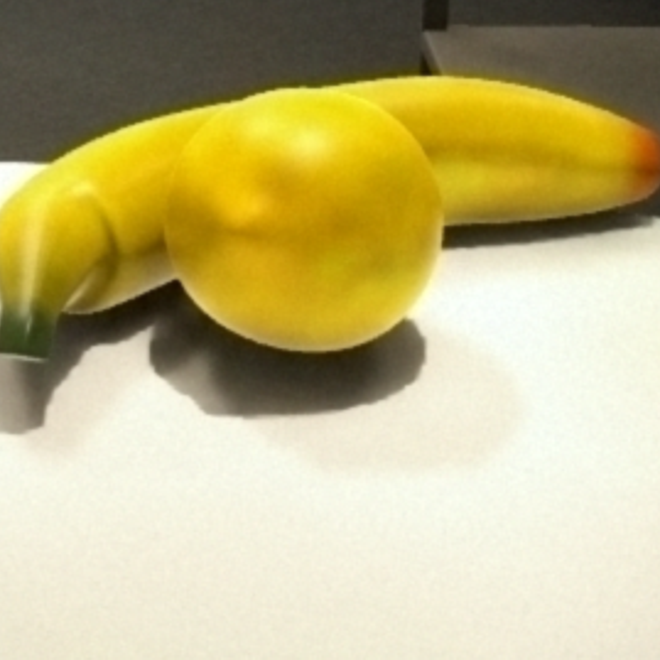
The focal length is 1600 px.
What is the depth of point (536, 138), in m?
0.37
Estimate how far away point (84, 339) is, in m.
0.33
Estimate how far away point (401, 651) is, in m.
0.23
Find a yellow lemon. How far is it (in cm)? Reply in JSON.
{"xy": [325, 187], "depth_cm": 28.8}
